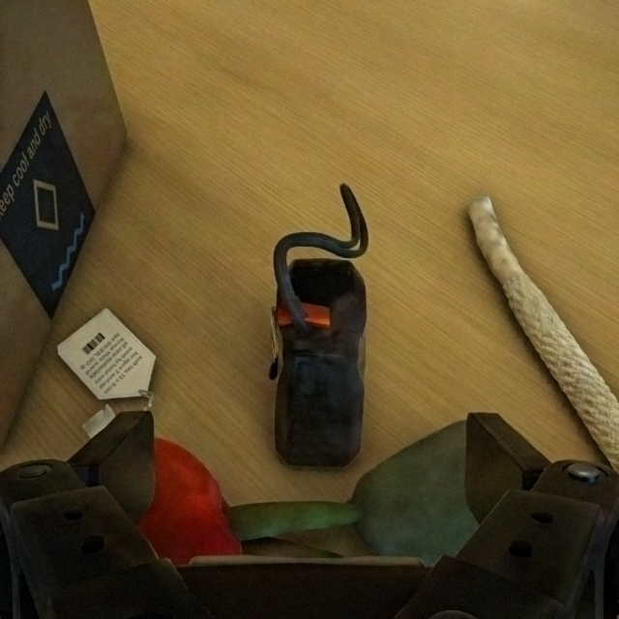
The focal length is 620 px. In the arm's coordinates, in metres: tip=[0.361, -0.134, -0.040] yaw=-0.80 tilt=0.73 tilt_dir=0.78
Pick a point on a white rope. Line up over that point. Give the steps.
White rope: at (515, 282)
Where the gripper would land: (309, 513)
Offset right in the image ≈ 0.099 m
Offset up in the image ≈ 0.122 m
Image right, in the arm's axes = (cos(yaw), sin(yaw)) = (cos(-0.80), sin(-0.80)) = (0.697, -0.717)
Image up, in the arm's axes = (-sin(yaw), cos(yaw)) = (0.717, 0.697)
Move = offset right × image right + offset up × image up = 0.099 × (0.697, -0.717) + 0.122 × (0.717, 0.697) = (0.156, 0.014) m
Goal = tip + move = (0.361, -0.134) + (0.156, 0.014) = (0.517, -0.120) m
Distance to move = √(0.156² + 0.014²) = 0.157 m
Lined up before the move (within 0.02 m)? 0.157 ≥ 0.02, so no
